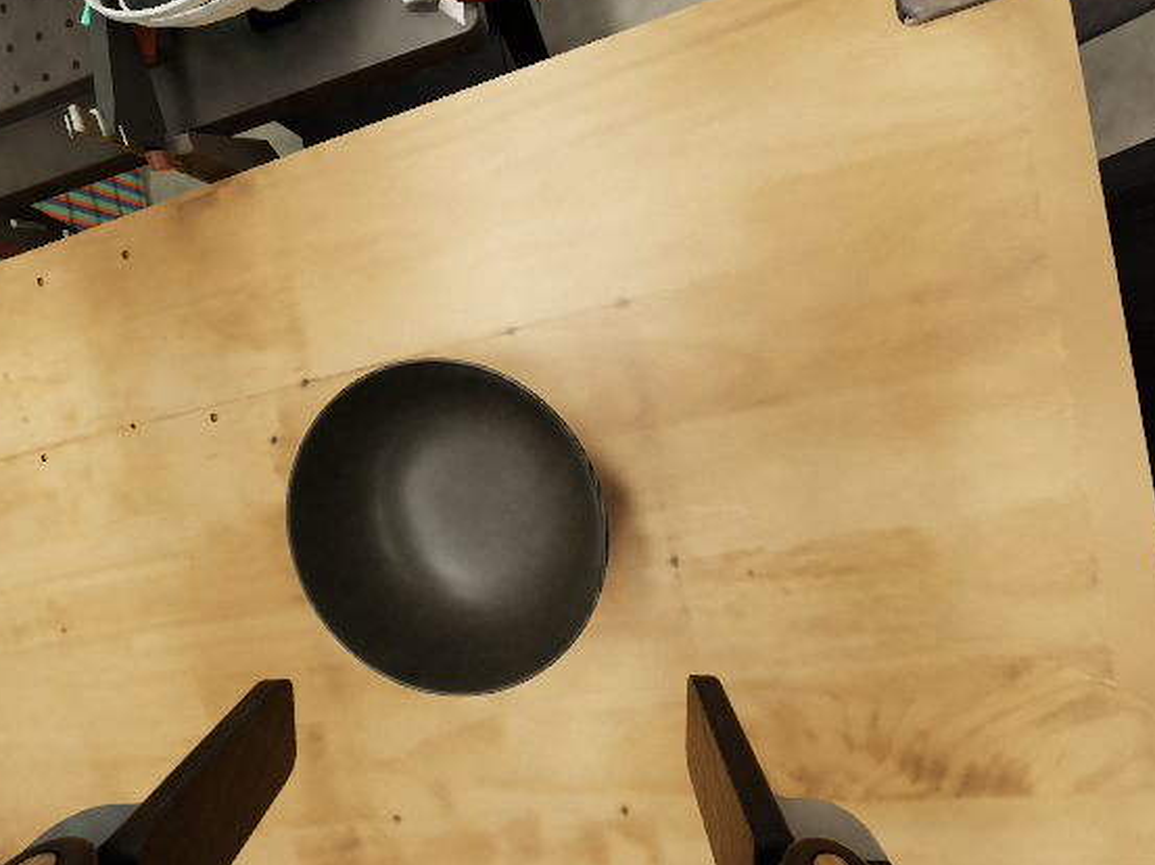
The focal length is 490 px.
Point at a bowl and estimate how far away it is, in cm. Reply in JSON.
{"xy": [399, 567], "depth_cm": 29.9}
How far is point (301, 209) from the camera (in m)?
0.31
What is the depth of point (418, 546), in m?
0.30
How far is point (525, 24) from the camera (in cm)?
75.8
